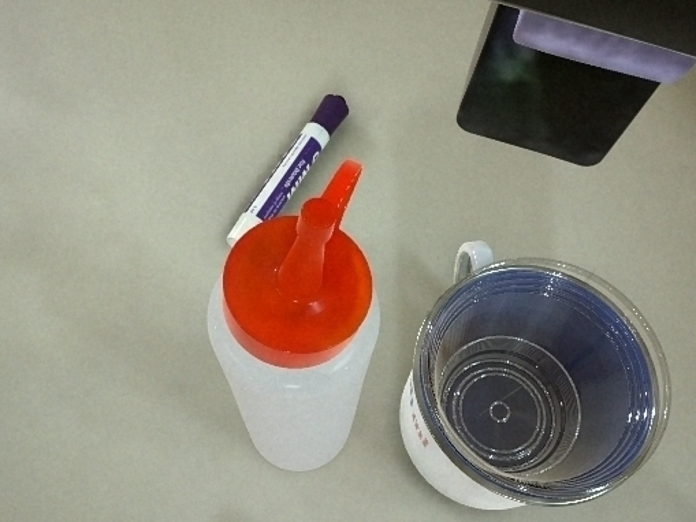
point (577,75) distance from viewpoint ... 7.9 cm
which farther point (432,219) or point (354,291) ... point (432,219)
camera range to point (440,10) ... 46.3 cm
point (432,219) ↔ point (577,75) distance ... 30.7 cm
farther of point (211,390) and point (111,52) ... point (111,52)
